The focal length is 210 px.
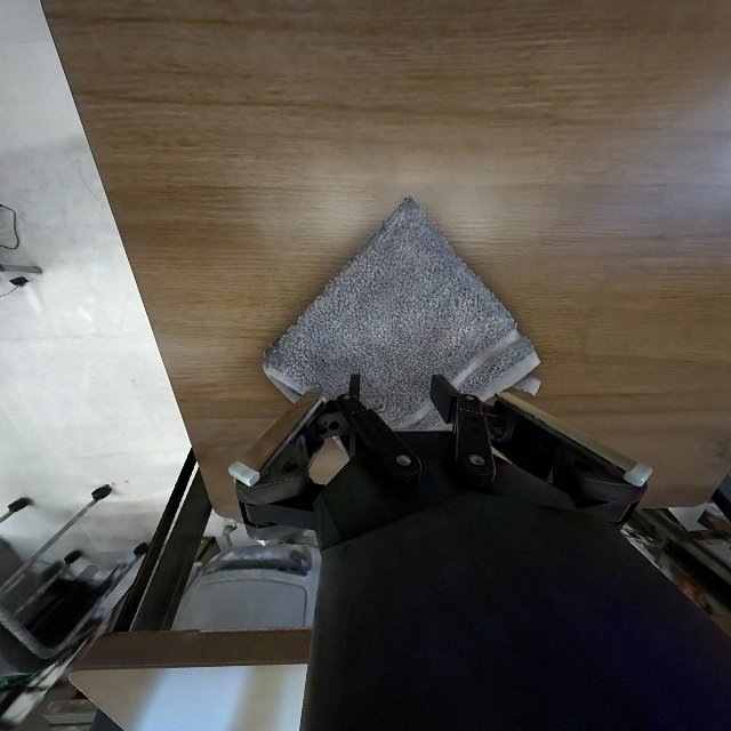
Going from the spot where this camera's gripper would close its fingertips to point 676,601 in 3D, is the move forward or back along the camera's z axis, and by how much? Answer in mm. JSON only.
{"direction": "back", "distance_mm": 142}

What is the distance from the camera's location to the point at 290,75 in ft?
0.457

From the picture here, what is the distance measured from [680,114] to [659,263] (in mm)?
99

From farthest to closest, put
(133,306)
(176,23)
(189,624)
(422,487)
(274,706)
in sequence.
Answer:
(133,306) > (189,624) > (274,706) > (176,23) > (422,487)

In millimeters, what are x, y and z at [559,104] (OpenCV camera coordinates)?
(133, -180, 146)

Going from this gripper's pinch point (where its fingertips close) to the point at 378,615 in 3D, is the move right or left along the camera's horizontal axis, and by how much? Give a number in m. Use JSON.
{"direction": "left", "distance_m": 0.022}

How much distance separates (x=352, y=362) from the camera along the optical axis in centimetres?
18.1

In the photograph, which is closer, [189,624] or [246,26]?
[246,26]

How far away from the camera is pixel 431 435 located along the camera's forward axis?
0.313 ft

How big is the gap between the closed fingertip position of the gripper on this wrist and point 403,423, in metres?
0.052

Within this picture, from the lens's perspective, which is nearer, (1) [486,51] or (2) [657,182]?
(1) [486,51]

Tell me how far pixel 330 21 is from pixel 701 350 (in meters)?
0.407

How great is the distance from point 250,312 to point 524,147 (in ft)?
0.806

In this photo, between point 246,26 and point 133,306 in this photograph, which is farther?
point 133,306

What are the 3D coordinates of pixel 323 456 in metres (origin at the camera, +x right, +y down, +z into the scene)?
(-0.047, 0.103, 0.240)

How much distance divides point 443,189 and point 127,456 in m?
1.704

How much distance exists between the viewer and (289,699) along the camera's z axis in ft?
0.488

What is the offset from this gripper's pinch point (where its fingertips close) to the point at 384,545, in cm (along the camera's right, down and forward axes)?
(-2.0, 2.0, -13.1)

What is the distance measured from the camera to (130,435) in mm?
1055

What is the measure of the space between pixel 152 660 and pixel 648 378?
1.508 ft

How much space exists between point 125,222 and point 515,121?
29.8cm

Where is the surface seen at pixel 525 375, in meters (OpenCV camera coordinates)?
(0.144, 0.009, 0.190)

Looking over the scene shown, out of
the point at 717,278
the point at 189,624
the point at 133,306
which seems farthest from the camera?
the point at 133,306

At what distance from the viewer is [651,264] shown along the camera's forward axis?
0.179 metres

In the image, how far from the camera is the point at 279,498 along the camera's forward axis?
0.070 meters

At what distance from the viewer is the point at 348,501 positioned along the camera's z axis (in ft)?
0.213

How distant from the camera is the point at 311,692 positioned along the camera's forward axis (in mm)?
35
